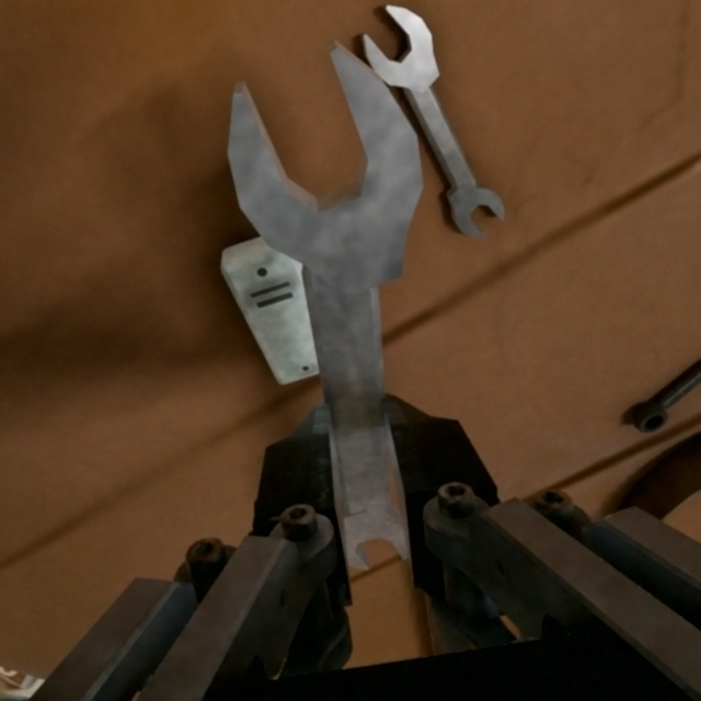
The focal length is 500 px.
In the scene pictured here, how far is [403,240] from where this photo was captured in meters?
0.10

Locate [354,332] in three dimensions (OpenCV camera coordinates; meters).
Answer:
(0.001, -0.004, 0.115)

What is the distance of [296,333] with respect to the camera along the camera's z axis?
0.15m

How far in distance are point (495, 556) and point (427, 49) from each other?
115mm

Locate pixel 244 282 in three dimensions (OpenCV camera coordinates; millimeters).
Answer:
(-30, -19, 141)

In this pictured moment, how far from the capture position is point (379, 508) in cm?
16.8

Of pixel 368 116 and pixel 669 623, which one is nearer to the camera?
pixel 669 623

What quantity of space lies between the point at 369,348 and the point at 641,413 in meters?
0.16

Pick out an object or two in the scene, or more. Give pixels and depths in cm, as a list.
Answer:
- grey spanner (370,214): 9.5 cm
- small spanner (421,68): 12.3 cm

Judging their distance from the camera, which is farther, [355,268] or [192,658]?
[355,268]

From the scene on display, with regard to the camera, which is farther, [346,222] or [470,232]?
[470,232]

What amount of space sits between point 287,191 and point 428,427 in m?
0.05

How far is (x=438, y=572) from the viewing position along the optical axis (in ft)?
0.28

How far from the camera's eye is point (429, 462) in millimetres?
91

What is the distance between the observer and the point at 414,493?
0.08 metres

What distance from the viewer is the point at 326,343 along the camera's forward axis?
0.12m

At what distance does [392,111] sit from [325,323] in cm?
4.6

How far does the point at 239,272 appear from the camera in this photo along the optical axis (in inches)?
5.48
